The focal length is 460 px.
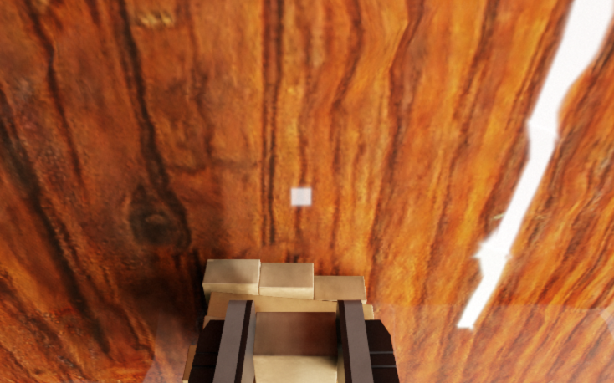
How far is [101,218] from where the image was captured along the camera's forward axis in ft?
0.642

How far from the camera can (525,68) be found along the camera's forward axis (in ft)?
0.501

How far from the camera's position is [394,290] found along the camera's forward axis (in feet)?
0.761

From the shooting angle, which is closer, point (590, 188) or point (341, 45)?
point (341, 45)

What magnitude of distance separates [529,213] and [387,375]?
0.118 meters

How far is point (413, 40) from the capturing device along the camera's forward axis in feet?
0.478

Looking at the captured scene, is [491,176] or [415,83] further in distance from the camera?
[491,176]

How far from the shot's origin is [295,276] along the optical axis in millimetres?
211

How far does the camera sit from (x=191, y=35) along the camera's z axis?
14.4cm

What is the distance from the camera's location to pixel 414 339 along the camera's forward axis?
26.1 cm

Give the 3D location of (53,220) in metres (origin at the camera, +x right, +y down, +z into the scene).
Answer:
(-0.108, 0.012, 0.197)

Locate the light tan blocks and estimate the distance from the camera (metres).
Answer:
(299, 281), 0.209 metres

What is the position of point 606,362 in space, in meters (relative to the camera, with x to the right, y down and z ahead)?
(0.182, 0.104, 0.280)

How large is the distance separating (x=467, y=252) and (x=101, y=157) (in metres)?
0.162

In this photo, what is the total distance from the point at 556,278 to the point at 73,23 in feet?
0.759

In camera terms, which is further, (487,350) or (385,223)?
(487,350)

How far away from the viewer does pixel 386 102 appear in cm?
16.0

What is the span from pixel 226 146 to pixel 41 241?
0.336 feet
